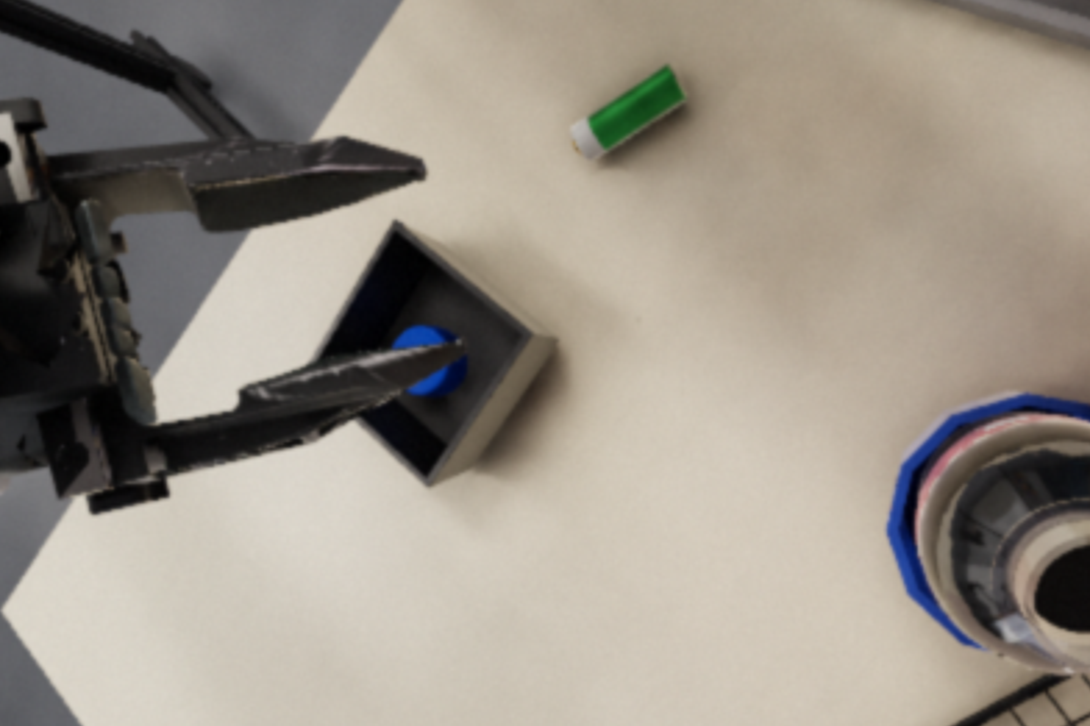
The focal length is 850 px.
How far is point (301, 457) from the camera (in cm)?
40.3
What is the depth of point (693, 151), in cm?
32.5
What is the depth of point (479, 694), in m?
0.374
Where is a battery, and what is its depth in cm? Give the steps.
Position in the image: (593, 137)
Endpoints: (576, 148), (678, 80)
Size in pixels = sqrt((678 - 576)^2 + (148 - 80)^2) = 123 px
True size ≈ 4.5 cm
Distance = focal length * true size / size in pixels = 850 * 4.5 / 123 = 31.1 cm
